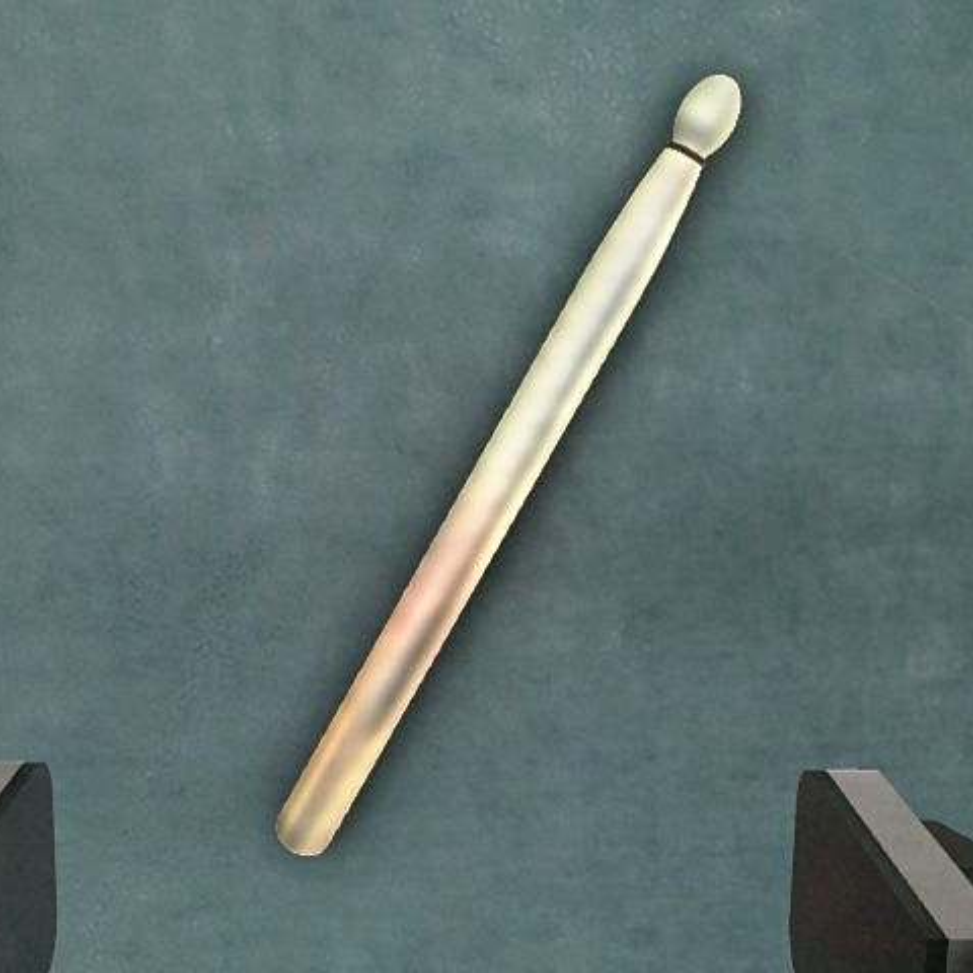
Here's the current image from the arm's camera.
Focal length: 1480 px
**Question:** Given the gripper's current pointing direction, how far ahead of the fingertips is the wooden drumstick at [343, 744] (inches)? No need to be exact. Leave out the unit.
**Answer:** 10

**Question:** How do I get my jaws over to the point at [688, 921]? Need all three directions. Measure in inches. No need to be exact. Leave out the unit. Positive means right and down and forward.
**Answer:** [3, 6, 10]

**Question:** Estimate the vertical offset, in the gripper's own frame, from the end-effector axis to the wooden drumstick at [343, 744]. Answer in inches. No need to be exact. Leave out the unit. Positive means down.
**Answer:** 3

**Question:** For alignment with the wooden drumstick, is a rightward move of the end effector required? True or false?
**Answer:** false

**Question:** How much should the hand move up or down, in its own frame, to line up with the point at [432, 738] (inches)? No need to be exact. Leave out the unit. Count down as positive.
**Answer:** 3

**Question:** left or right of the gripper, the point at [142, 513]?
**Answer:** left

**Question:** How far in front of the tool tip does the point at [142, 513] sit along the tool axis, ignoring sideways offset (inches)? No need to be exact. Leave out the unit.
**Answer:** 11

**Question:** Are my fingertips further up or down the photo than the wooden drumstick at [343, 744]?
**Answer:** down

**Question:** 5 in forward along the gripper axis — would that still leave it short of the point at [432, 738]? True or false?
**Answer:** true

